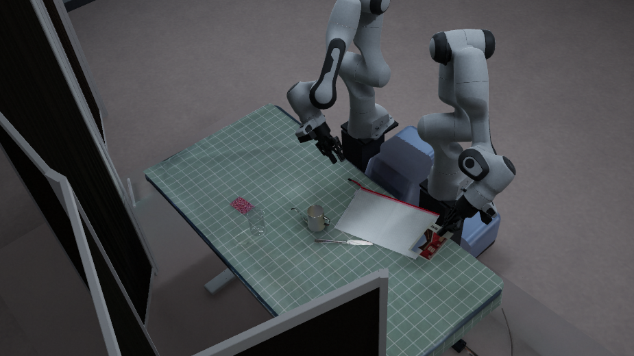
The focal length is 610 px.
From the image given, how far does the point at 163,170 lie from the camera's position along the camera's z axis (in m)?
2.67

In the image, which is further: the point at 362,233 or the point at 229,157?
the point at 229,157

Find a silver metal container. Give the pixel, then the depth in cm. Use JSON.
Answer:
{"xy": [312, 214], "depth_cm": 239.3}

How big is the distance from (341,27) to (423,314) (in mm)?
1065

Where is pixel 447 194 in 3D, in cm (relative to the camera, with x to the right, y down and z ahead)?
(52.0, 6.4, 240.3)

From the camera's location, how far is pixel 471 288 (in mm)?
2145

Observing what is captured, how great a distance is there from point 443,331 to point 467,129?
71.4 centimetres

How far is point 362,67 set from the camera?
2.46 metres

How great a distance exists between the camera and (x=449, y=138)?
7.227ft

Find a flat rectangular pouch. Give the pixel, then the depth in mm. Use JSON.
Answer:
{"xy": [404, 220], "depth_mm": 2377}

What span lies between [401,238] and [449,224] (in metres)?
0.27

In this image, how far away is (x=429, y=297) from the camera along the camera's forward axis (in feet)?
6.99

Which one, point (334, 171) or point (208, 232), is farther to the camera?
point (334, 171)

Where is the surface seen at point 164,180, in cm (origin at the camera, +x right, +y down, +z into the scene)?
(-65.6, 1.0, 262.3)

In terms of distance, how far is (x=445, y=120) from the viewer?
2189 mm

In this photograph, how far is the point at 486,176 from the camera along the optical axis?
6.382 ft

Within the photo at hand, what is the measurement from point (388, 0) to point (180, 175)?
1144 millimetres

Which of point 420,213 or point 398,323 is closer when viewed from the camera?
point 398,323

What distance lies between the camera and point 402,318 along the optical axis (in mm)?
2080

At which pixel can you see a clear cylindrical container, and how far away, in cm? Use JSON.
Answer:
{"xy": [253, 222], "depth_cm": 231.0}
